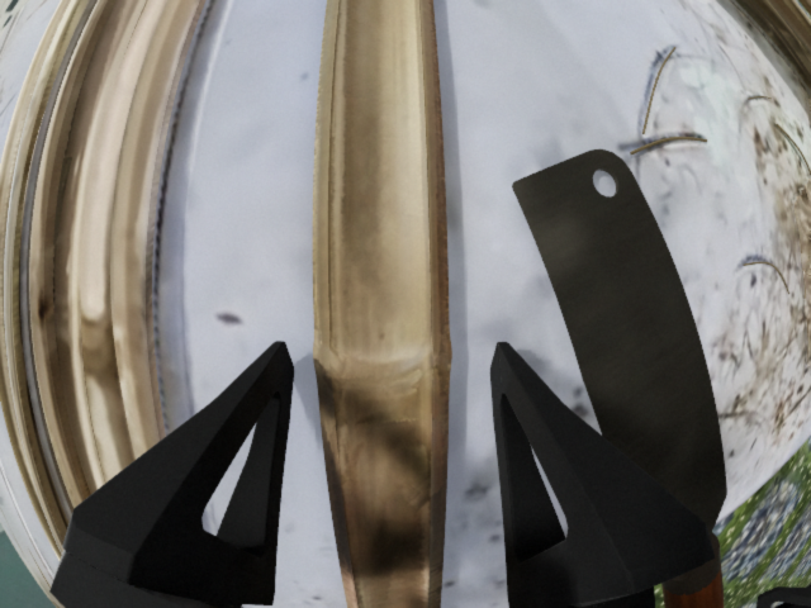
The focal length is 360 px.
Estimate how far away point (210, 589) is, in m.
0.049
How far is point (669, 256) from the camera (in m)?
0.103
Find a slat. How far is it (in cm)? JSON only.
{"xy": [136, 373], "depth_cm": 10.6}
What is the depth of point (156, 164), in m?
0.100
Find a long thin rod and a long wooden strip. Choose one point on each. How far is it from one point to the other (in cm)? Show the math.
Long thin rod: pixel (14, 379), depth ≈ 9.4 cm
Long wooden strip: pixel (364, 82), depth ≈ 10.2 cm
Gap in the image plane ≈ 20.2 cm
Depth gap = 10.2 − 9.4 = 0.8 cm
Total distance = √(gap in the image plane² + depth gap²) = √(20.2² + 0.8²) = 20.2 cm
